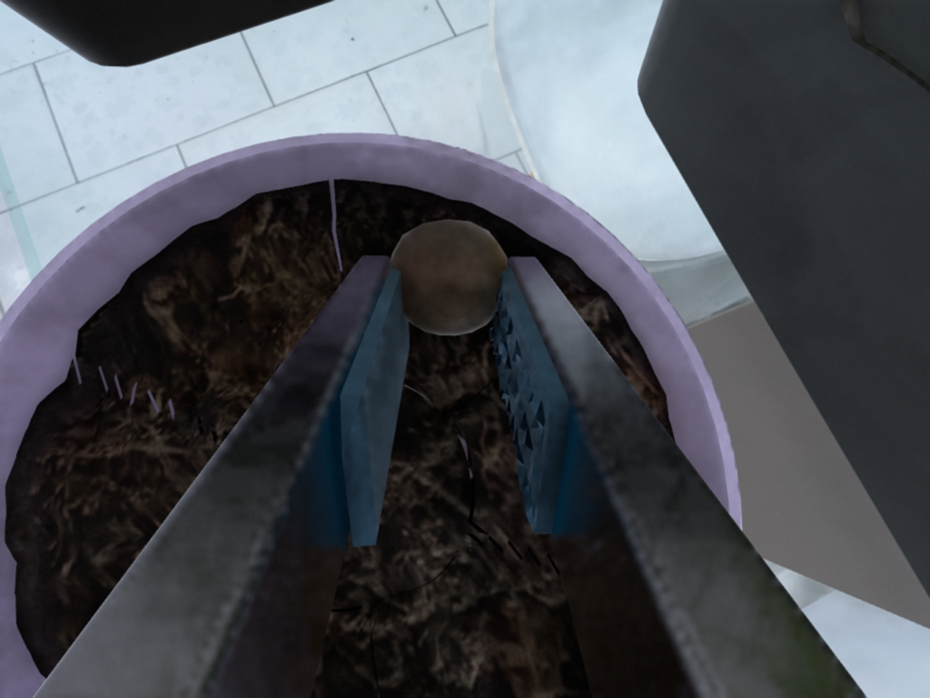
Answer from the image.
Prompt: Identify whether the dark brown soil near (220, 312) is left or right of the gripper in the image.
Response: Left for the dark brown soil near (220, 312).

